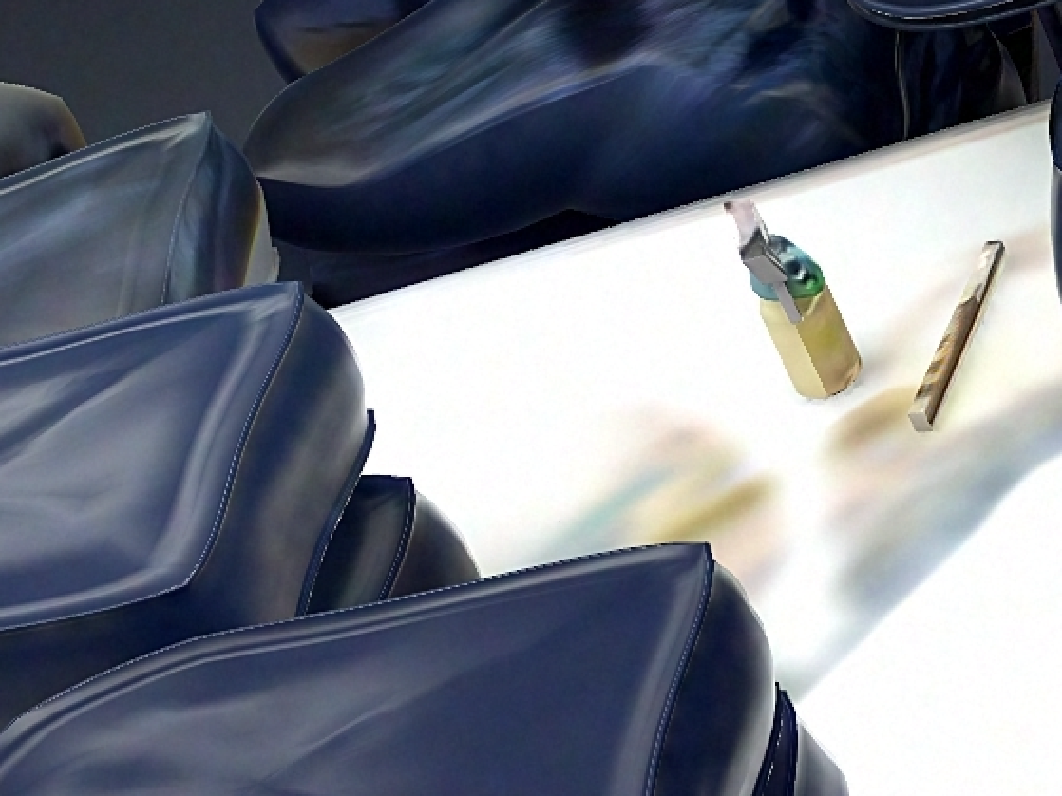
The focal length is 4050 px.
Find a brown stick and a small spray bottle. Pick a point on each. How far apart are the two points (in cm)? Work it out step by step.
Brown stick: at (948, 367), depth ~ 262.3 cm
Small spray bottle: at (802, 352), depth ~ 264.9 cm
Offset in the image plane ~ 9.3 cm
Depth offset = 264.9 - 262.3 = 2.6 cm
Distance = sqrt(offset in the image plane**2 + depth offset**2) = sqrt(9.3**2 + 2.6**2) = 9.7 cm
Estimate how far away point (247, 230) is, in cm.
297.5
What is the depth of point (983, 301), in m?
2.668
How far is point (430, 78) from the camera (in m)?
3.150
